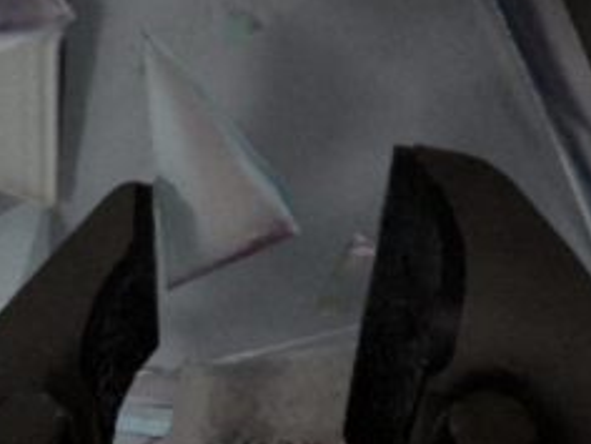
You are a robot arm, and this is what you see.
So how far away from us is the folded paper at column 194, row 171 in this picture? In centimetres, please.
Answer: 11.7 centimetres, roughly.
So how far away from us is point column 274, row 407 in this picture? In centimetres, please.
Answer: 14.4 centimetres, roughly.
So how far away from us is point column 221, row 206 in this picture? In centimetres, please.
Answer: 11.7 centimetres, roughly.
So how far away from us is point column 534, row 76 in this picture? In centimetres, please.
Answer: 16.3 centimetres, roughly.
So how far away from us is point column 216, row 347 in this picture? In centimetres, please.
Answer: 22.2 centimetres, roughly.
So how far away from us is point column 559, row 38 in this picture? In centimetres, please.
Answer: 15.7 centimetres, roughly.
